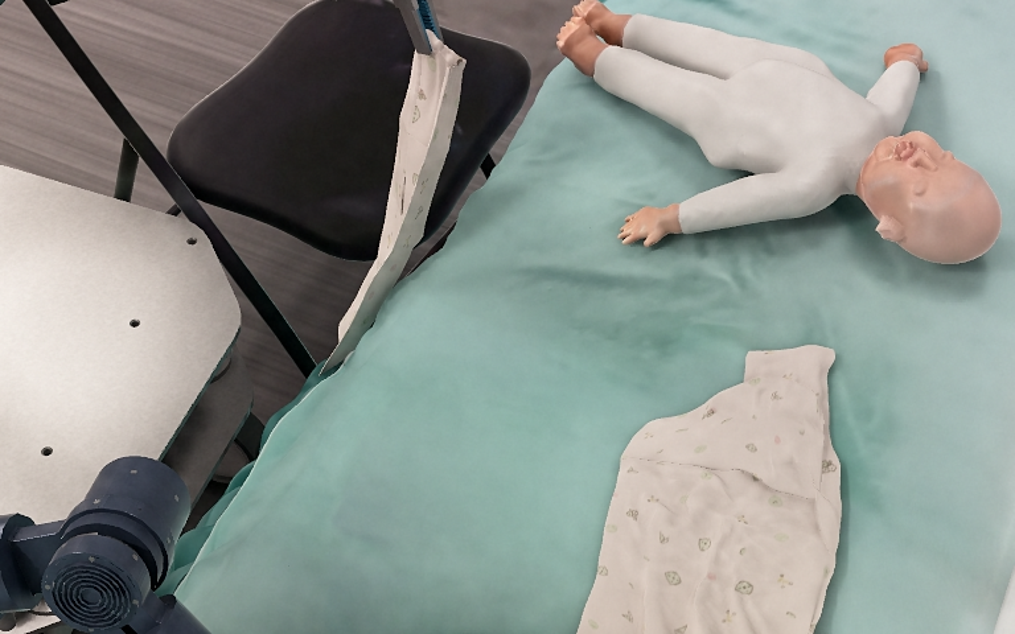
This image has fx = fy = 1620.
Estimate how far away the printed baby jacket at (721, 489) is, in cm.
141.8
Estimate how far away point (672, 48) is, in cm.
173.4
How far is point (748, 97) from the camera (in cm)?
163.1
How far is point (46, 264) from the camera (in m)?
1.94
